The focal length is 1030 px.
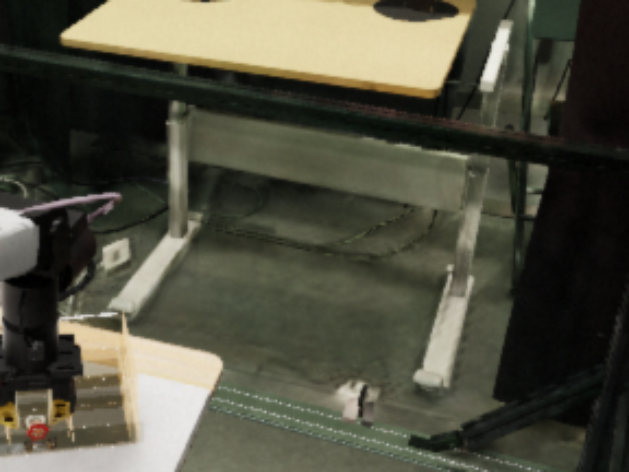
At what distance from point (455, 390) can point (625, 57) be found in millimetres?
847

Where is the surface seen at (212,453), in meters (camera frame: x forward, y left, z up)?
(2.107, 0.208, -0.441)

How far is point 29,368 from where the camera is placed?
1.016m

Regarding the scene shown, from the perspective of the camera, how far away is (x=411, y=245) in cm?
286.3

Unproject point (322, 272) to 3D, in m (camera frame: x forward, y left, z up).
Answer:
(2.718, -0.016, -0.093)

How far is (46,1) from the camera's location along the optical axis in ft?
8.749

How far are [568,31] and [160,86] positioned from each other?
1.096 meters

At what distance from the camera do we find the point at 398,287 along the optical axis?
2.683m

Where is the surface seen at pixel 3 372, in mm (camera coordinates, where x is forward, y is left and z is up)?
(1011, 312, -138)

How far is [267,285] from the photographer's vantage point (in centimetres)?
264.7

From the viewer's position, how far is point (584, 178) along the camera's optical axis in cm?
197.5

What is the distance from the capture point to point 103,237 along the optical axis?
9.156 ft

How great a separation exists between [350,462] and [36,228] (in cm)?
133.7

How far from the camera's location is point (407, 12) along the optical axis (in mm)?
2336

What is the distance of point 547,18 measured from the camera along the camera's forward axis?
8.220 feet

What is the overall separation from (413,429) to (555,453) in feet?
0.922

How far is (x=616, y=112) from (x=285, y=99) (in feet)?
1.896
